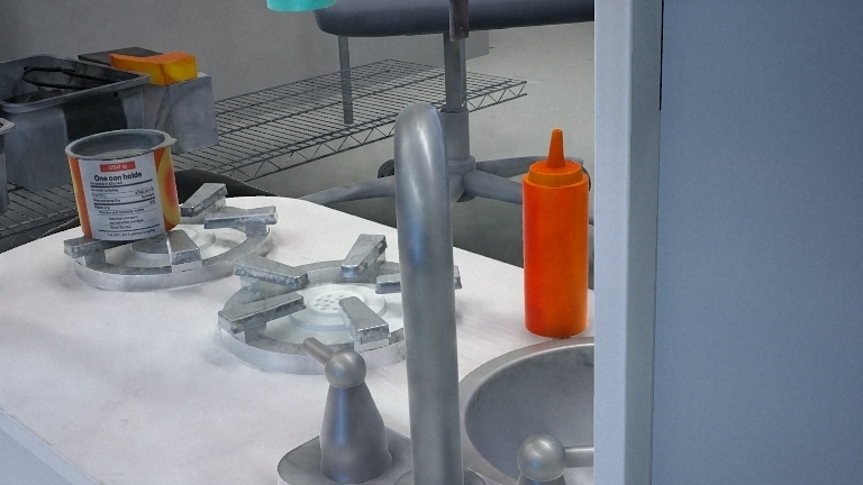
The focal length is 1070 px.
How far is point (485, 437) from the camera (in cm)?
53.2
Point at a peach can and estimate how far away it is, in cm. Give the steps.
Pixel: (109, 201)
Endpoints: (76, 201), (176, 186)
Size in pixels = √((176 − 76)² + (201 − 186)²) = 101 px
Physical size ≈ 6.2 cm
Distance from the camera = focal length × physical size / size in pixels = 1070 × 6.2 / 101 = 65.7 cm
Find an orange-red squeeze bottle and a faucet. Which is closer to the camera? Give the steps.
Orange-red squeeze bottle: pixel (557, 264), depth ≈ 56.5 cm
Faucet: pixel (421, 144), depth ≈ 37.8 cm
Compare the depths: 37.8 < 56.5
Closer to the camera: faucet
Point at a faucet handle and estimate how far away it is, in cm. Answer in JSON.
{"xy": [356, 458], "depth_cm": 43.2}
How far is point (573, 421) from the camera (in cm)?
56.6
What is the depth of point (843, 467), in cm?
21.5
